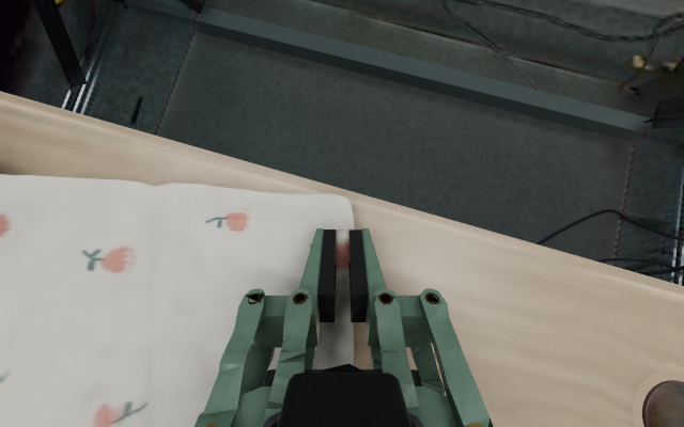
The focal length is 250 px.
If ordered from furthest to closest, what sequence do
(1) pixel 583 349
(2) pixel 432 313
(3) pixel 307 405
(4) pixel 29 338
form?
(1) pixel 583 349 > (4) pixel 29 338 > (2) pixel 432 313 > (3) pixel 307 405

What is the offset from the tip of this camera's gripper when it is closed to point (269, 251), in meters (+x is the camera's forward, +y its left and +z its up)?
(0.011, 0.049, -0.006)

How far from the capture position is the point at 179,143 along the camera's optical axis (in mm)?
183

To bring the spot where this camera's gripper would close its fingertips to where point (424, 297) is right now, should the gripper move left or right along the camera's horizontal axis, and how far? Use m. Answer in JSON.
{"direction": "right", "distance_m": 0.035}

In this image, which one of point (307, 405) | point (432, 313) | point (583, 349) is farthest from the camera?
point (583, 349)

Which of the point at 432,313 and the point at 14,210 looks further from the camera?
the point at 14,210

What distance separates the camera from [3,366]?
0.470 ft

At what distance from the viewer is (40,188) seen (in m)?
0.16

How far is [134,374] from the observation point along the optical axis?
16.0 centimetres

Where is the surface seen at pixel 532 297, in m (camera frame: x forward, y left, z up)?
(0.175, -0.132, -0.058)

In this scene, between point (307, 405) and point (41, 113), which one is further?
point (41, 113)

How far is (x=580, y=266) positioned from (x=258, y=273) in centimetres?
22.4

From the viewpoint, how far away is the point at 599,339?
0.17m

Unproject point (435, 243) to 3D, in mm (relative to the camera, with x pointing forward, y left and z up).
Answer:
(178, -66, -21)

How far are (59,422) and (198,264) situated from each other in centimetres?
11.2

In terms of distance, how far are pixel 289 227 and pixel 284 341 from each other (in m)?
0.09

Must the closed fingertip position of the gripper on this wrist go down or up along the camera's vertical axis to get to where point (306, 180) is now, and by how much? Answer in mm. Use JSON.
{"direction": "up", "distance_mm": 43}

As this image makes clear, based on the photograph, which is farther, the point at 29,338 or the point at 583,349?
the point at 583,349

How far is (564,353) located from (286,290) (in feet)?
0.63

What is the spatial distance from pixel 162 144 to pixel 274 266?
0.12 m

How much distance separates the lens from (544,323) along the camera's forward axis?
17.3 centimetres

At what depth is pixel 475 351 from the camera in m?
0.17

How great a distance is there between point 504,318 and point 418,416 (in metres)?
0.14

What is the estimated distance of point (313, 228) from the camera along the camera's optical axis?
171 mm

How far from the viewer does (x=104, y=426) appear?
0.497ft

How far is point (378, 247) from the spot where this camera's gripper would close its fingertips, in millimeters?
30

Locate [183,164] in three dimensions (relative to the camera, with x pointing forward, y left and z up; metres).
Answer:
(0.182, 0.114, 0.035)
